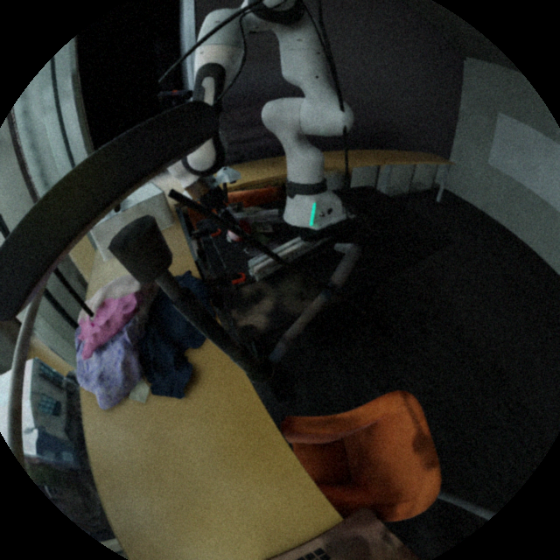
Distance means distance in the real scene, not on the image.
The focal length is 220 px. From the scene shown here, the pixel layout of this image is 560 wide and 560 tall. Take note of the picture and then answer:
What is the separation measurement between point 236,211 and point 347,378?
103.3 cm

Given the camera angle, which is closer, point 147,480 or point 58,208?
point 58,208

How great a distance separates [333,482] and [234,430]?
1.320ft

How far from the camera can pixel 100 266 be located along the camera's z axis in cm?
70.5

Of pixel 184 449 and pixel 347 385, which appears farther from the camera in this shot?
pixel 347 385

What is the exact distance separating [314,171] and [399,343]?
47.19 inches

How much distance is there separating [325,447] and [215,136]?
847mm

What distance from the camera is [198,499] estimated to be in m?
0.23

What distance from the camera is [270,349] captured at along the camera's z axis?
1.27 m

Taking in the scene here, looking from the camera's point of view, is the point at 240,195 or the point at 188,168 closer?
the point at 188,168

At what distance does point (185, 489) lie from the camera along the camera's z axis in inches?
9.61

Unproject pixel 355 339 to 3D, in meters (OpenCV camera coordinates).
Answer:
(0.476, 0.371, 1.291)

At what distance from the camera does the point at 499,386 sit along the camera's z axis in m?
0.86

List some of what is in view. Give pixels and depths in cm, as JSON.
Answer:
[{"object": "pale grey clothing", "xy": [140, 317], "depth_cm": 43.4}, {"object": "purple patterned clothing", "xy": [109, 367], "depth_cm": 35.9}]

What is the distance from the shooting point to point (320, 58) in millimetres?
319

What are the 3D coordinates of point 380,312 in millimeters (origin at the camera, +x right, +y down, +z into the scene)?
(704, 231, 1422)

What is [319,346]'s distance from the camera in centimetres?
114.4

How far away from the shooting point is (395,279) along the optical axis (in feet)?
5.40
